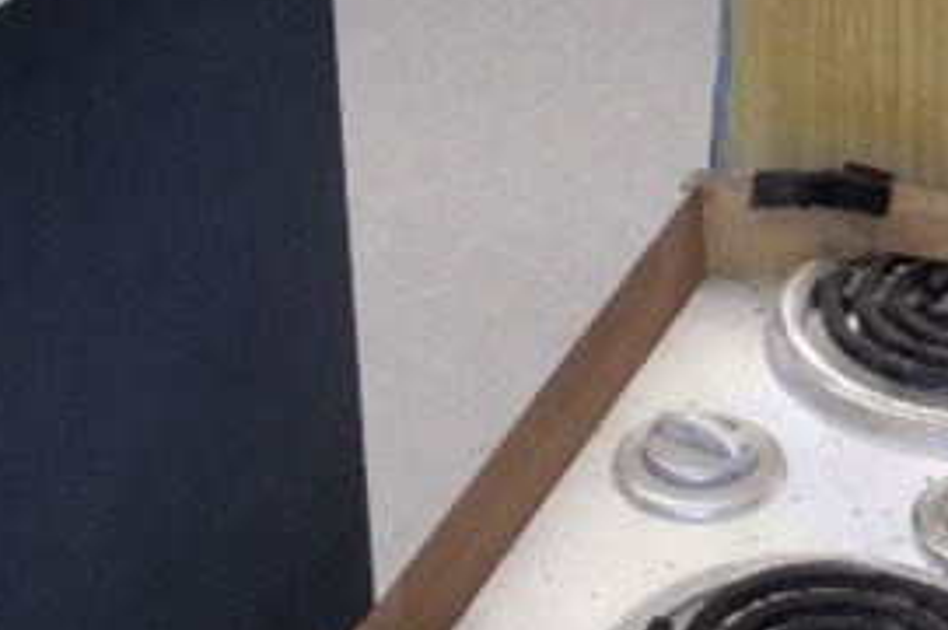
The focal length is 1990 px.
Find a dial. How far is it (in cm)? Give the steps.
Pixel: (673, 449)
Edges: (644, 449), (755, 449)
Size in the image = 755 - 644 = 111 px
True size ≈ 3.4 cm
Distance = focal length × true size / size in the image = 1990 × 3.4 / 111 = 61.0 cm
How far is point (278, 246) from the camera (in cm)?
76.4
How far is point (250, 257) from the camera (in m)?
0.744
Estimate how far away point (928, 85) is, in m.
0.714
